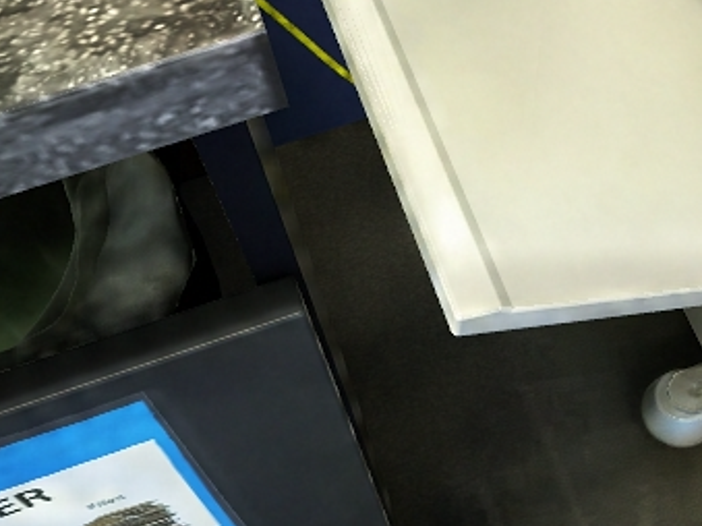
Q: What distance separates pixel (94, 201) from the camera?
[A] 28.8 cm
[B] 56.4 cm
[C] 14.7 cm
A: B
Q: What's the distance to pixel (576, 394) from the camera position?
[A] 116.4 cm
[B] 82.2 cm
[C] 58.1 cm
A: A
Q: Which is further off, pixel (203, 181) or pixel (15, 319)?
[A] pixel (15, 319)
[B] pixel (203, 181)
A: B
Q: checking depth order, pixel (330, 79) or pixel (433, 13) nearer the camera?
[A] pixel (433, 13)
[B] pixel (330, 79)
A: A
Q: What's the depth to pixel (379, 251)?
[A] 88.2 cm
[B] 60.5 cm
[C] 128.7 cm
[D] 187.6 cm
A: C
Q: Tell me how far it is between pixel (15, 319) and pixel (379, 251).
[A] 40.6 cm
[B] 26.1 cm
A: A
